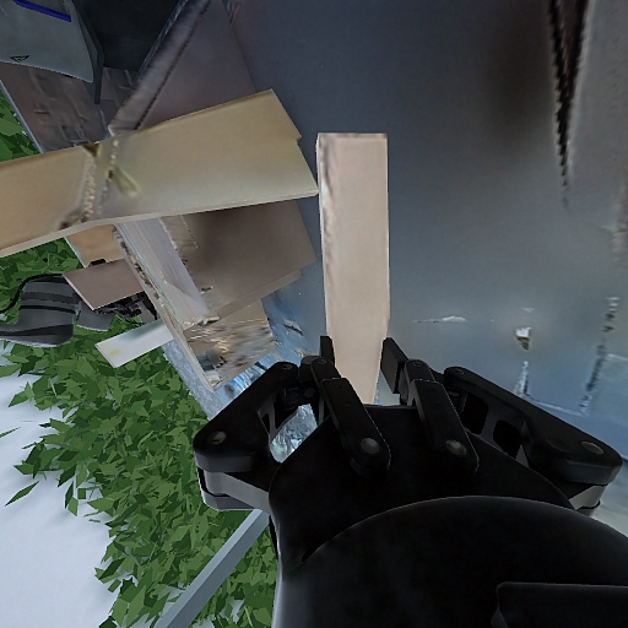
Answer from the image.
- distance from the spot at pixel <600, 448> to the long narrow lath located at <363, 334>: 4.2 inches.
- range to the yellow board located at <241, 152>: 8.6 inches.
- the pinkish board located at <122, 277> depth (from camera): 16.8 inches.
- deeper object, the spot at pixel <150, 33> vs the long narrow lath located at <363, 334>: The spot at pixel <150, 33>.
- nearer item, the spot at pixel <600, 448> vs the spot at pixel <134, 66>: The spot at pixel <600, 448>.
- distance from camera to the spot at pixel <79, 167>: 6.5 inches.
